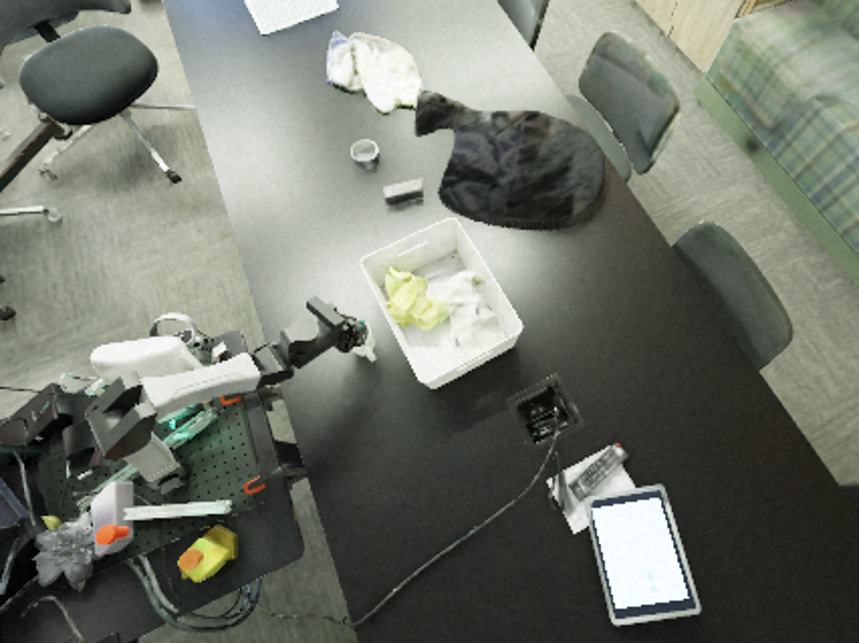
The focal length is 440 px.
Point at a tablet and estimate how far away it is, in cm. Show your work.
Position in the image: (624, 525)
Opposite edges: (599, 565), (681, 546)
Size in the image = √((681 - 599)² + (565 - 546)²) = 84 px
Real size ≈ 19.3 cm
Depth = focal length × real size / size in the image = 440 × 19.3 / 84 = 101.1 cm
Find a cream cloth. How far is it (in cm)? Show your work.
Position in the image: (384, 61)
Opposite edges: (359, 78), (415, 64)
Size in the image = √((415 - 359)² + (78 - 64)²) = 58 px
Real size ≈ 20.6 cm
Depth = focal length × real size / size in the image = 440 × 20.6 / 58 = 156.3 cm
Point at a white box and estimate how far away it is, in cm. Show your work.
Position in the image: (438, 252)
Opposite edges: (409, 235), (477, 366)
Size in the image = √((477 - 409)² + (366 - 235)²) = 148 px
Real size ≈ 40.0 cm
Depth = focal length × real size / size in the image = 440 × 40.0 / 148 = 118.9 cm
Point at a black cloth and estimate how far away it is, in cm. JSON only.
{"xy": [511, 190], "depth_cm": 138.7}
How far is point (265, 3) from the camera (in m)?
1.722
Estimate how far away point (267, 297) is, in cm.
127.2
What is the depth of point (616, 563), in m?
1.011
